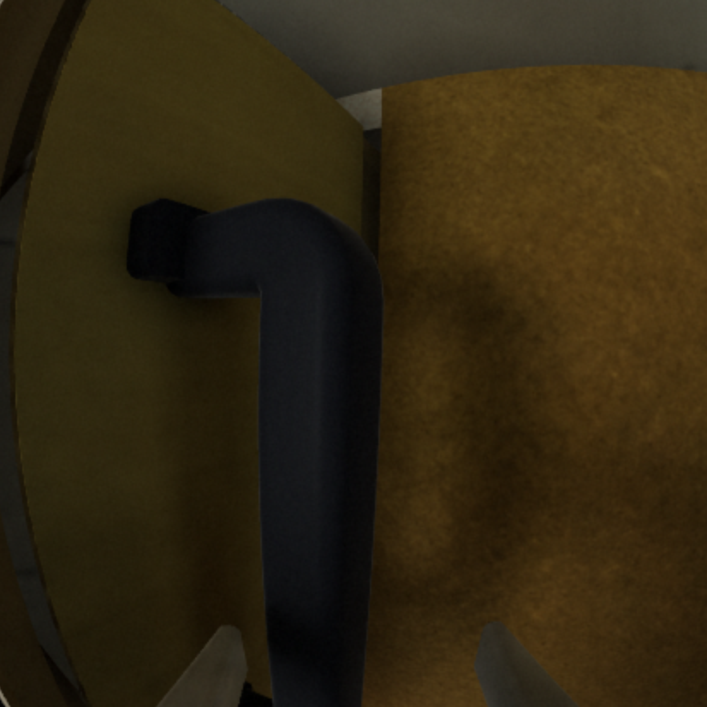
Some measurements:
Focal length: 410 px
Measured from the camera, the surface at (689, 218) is 151 millimeters away.
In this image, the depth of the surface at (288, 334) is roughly 84 millimeters.
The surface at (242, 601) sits 142 millimeters from the camera.
